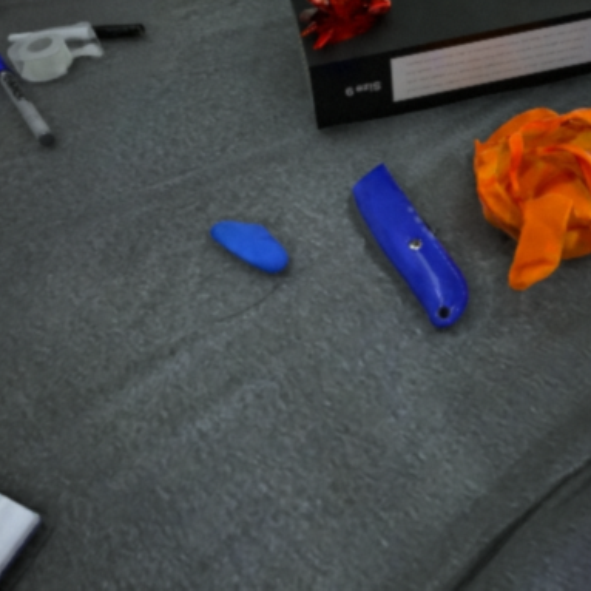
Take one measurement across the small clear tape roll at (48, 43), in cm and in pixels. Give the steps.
True size ≈ 7.8 cm
Opposite edges: (15, 66), (95, 32)
Apparent size = sqrt((95 - 15)^2 + (66 - 32)^2) = 87 px
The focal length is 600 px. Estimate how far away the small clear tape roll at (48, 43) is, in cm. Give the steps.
Depth = focal length * true size / apparent size = 600 * 7.8 / 87 = 53.8 cm
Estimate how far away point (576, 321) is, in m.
0.339
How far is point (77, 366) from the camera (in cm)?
35.8
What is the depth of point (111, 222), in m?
0.431
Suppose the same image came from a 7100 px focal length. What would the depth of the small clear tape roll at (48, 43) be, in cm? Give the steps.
Depth = focal length * true size / apparent size = 7100 * 7.8 / 87 = 636.6 cm
